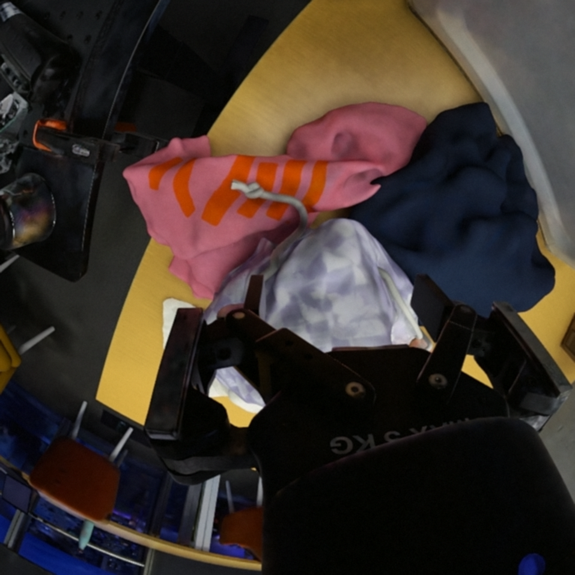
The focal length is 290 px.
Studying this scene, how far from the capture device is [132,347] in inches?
13.97

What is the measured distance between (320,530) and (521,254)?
0.295m

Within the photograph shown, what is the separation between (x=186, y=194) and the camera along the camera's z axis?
0.632 feet

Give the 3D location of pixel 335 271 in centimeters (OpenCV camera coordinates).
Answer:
(2.7, -0.9, 16.1)

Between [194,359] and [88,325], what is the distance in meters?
1.535

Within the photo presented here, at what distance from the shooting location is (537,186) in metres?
0.222

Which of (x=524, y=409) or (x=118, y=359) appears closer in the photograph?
(x=524, y=409)

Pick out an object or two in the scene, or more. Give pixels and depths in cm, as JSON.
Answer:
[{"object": "metal cup", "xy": [16, 206], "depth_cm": 17.6}, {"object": "white cord", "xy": [252, 191], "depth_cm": 19.8}]

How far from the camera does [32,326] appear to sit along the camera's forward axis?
125.9 centimetres

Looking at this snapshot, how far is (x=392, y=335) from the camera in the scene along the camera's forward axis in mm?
261

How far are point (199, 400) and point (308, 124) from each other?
0.232 metres

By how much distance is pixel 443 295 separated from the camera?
13.0 centimetres

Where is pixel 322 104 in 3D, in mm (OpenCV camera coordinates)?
(32, -167, 224)

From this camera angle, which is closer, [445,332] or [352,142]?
[445,332]

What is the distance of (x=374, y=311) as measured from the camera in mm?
182

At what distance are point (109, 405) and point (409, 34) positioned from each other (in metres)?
0.680

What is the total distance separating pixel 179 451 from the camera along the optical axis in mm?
63
